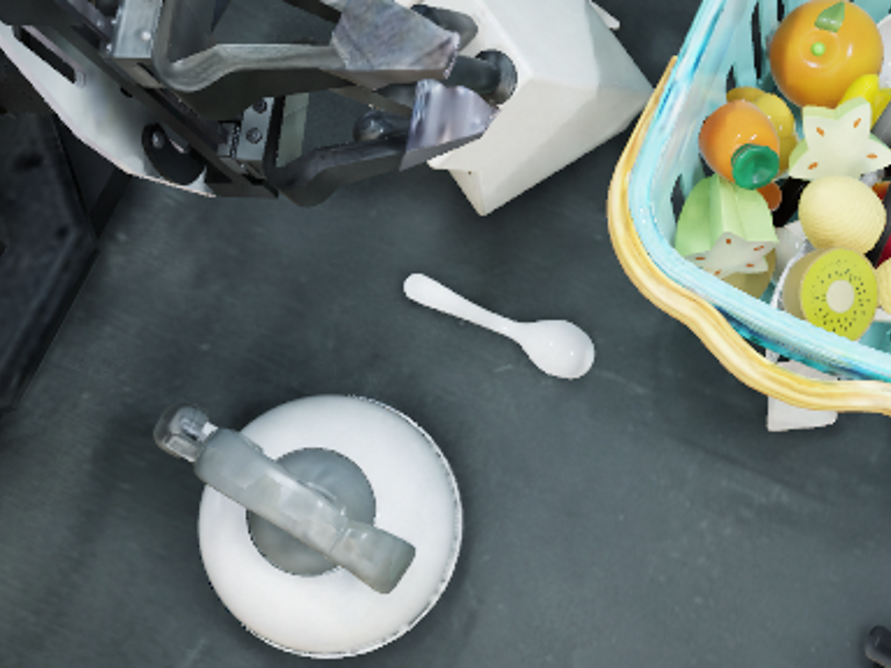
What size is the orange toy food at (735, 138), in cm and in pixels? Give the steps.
Physical span ≈ 4.4 cm
Edges: (710, 113), (774, 178)
Apparent span = sqrt((774 - 710)^2 + (178 - 113)^2) = 91 px
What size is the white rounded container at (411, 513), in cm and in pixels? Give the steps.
Physical span ≈ 12.1 cm
Edges: (197, 532), (463, 519)
Apparent span = sqrt((463 - 197)^2 + (532 - 519)^2) = 266 px
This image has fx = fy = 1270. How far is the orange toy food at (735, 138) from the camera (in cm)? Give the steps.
Depth = focal length * physical span / apparent span = 1270 * 4.4 / 91 = 61.4 cm
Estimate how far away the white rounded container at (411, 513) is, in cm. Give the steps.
Depth = focal length * physical span / apparent span = 1270 * 12.1 / 266 = 57.8 cm
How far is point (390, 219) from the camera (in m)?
0.662
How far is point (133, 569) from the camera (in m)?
0.619
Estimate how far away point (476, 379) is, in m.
0.645
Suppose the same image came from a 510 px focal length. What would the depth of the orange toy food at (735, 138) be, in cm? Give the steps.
Depth = focal length * physical span / apparent span = 510 * 4.4 / 91 = 24.7 cm
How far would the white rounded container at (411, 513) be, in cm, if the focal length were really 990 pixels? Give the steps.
Depth = focal length * physical span / apparent span = 990 * 12.1 / 266 = 45.0 cm
